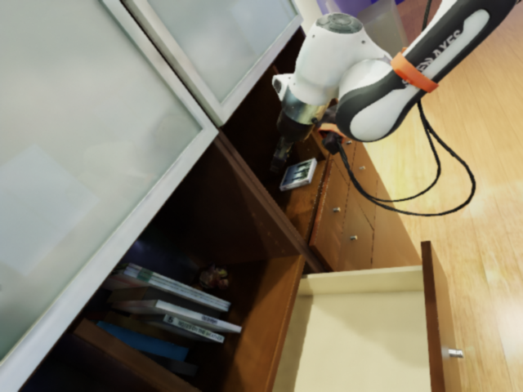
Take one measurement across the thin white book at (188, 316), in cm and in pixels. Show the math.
Physical size ≈ 23.8 cm
Edges: (123, 301), (241, 328)
Apparent size = sqrt((241 - 123)^2 + (328 - 301)^2) = 121 px
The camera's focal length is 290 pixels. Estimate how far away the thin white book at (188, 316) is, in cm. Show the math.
Depth = focal length * physical size / apparent size = 290 * 23.8 / 121 = 57.0 cm
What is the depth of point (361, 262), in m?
0.927
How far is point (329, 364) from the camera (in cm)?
58.9
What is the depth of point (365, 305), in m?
0.638
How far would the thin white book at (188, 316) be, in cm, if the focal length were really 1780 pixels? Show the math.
Depth = focal length * physical size / apparent size = 1780 * 23.8 / 121 = 350.1 cm
